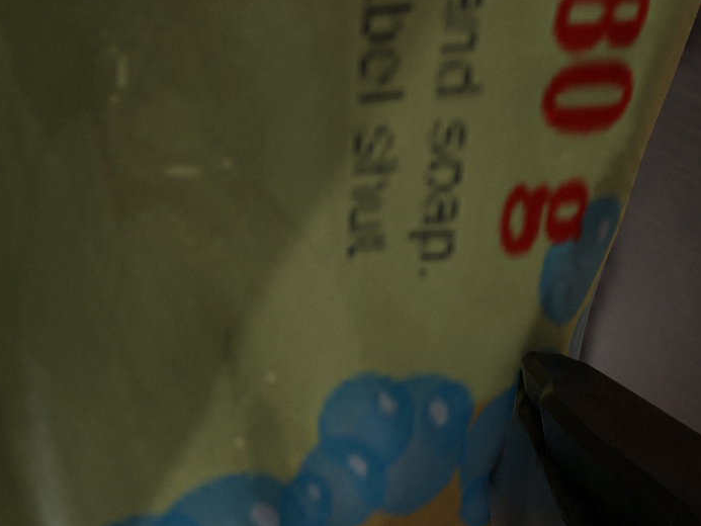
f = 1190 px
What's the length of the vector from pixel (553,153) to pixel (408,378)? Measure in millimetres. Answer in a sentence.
As the crow flies, pixel (553,153) to pixel (408,378) is 15 millimeters.

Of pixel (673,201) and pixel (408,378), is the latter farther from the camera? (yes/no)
no

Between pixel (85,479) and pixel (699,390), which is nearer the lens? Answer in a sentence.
When pixel (699,390) and pixel (85,479) are compared by distance to the camera, the closer is pixel (85,479).

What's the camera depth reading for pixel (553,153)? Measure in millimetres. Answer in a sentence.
The z-distance from the camera to pixel (553,153) is 63 millimeters.

